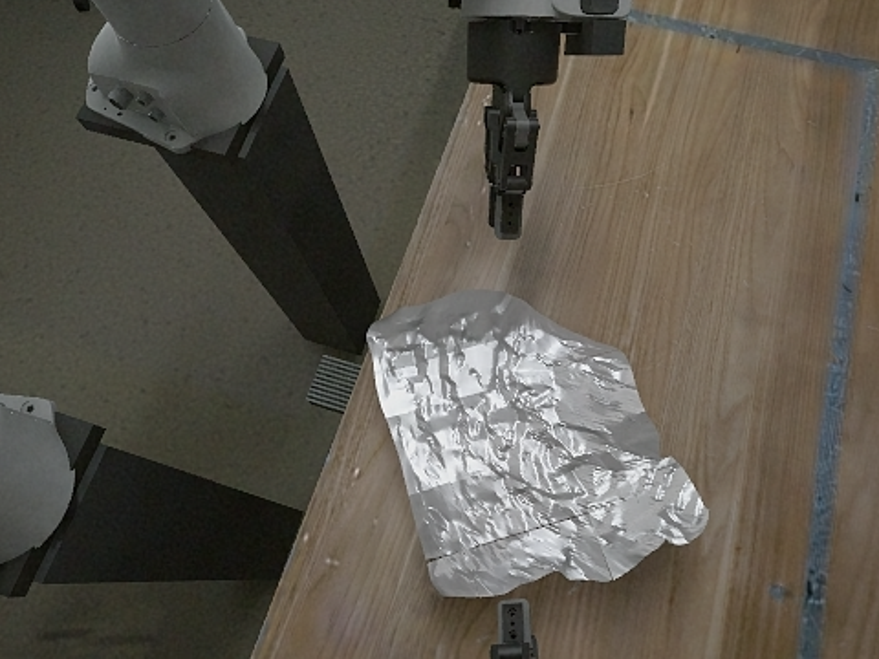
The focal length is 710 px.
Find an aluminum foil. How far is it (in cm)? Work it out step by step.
Position in the image: (552, 445)
Edge pixels: (496, 291), (579, 578)
Span in the image = sqrt((579 - 496)^2 + (578 - 291)^2) = 299 px
Physical span ≈ 26.4 cm
Distance = focal length * physical span / span in the image = 710 * 26.4 / 299 = 62.7 cm
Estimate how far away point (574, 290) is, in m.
0.76
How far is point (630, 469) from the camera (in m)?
0.62
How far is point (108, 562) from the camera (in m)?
0.80
